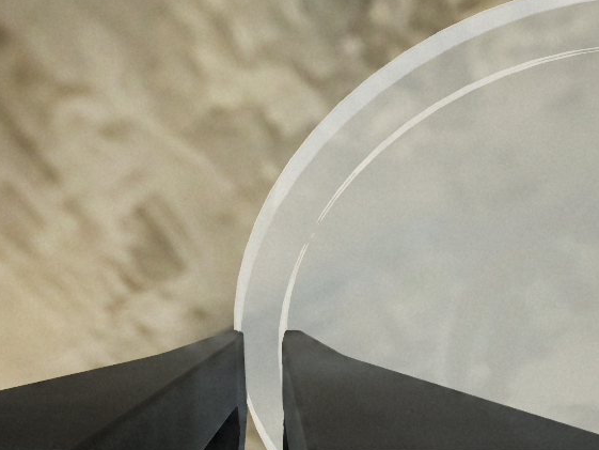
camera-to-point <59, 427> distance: 42 mm.
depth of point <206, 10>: 89 mm.
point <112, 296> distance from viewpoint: 109 mm.
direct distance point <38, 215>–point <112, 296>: 18 mm.
